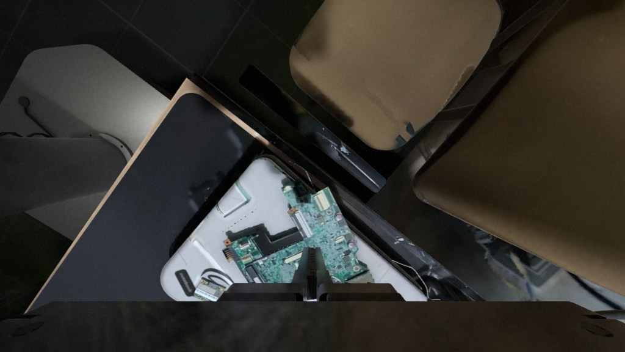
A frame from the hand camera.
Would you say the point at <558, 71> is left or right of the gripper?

right

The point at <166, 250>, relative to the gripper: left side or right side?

left

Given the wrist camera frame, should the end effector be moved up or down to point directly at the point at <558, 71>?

up

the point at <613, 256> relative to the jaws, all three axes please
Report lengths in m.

right by 0.262 / down by 0.012 / forward by 0.028

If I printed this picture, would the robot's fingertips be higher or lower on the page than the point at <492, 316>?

higher

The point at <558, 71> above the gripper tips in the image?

yes

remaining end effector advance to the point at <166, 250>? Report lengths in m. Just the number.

0.110

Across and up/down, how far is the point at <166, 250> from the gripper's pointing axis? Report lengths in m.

left by 0.188 / down by 0.036

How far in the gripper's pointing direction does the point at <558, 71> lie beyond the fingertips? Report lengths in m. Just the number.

0.132

